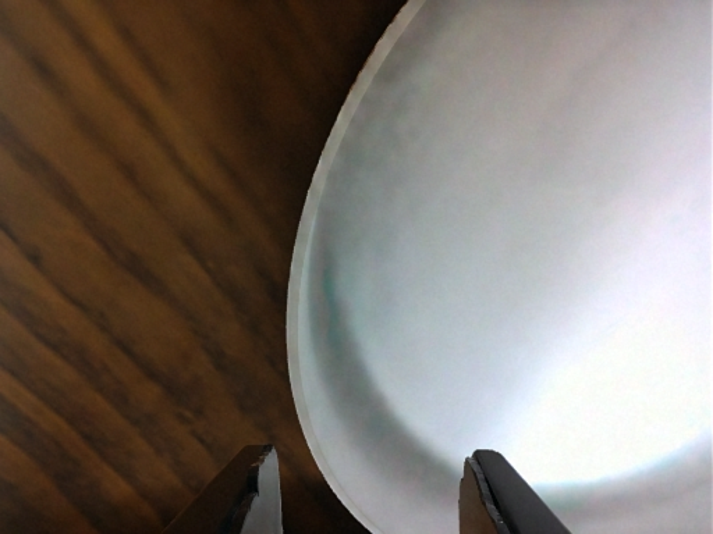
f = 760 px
- How far from the camera would you say point (x=517, y=426) is, in cm?
- ~19.3cm
- From this vantage point, how far off is point (x=396, y=160), in cm?
- ~14.8cm
- is point (x=684, y=102) behind point (x=408, y=459) depth-wise
(Y/N)
- N
- What's the camera's distance to point (x=600, y=61), in cm?
- ~15.1cm
